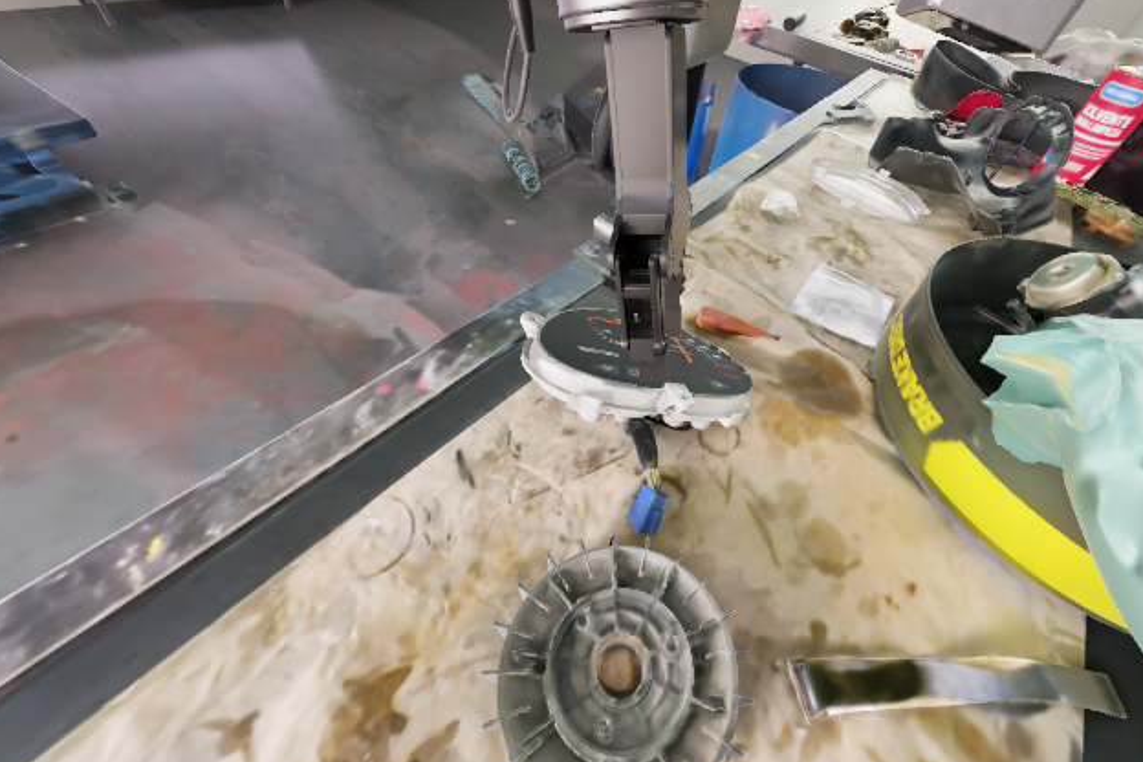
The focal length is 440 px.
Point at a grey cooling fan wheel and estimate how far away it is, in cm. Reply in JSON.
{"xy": [632, 746], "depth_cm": 22.2}
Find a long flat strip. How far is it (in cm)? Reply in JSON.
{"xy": [942, 674], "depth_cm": 28.7}
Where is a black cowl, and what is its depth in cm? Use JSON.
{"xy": [916, 154], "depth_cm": 68.7}
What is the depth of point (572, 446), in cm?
36.2
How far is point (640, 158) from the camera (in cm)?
17.9
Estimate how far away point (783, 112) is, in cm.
149.2
